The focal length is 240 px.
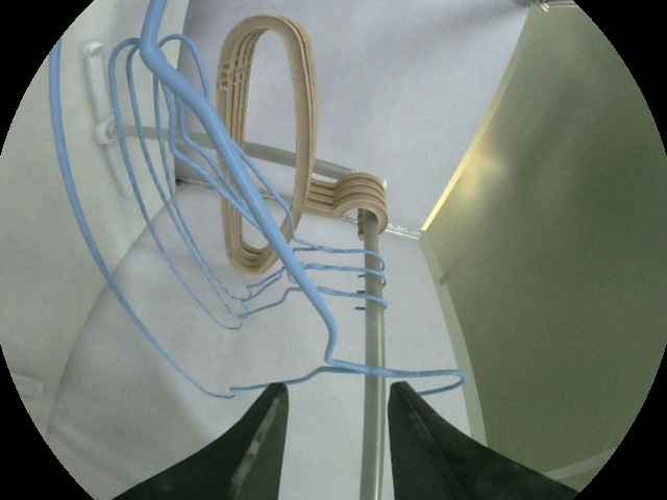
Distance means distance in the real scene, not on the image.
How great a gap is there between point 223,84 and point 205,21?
23.93 inches

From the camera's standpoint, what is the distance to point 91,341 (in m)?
0.293

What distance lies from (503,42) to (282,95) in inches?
28.39

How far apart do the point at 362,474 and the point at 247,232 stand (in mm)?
648

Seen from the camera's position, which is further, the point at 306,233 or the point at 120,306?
the point at 306,233

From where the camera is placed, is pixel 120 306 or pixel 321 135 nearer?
pixel 120 306

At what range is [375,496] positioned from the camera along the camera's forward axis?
116 millimetres

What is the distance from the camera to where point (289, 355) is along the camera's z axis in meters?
0.454

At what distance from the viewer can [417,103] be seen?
586 millimetres

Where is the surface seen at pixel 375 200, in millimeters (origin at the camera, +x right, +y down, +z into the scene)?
(51, -59, 279)

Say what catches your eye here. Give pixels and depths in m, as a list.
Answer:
- blue hanger [146,54]: 0.025 m
- beige hanger [302,206]: 0.293 m

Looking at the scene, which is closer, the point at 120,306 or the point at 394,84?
the point at 120,306

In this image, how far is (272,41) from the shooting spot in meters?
0.461

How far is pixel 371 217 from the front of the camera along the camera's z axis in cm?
30.3

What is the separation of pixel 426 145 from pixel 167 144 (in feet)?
2.651

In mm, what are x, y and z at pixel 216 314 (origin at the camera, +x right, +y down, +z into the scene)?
(-256, 140, 466)

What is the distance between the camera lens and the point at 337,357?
48.1 centimetres

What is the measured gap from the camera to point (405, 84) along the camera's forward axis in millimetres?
549
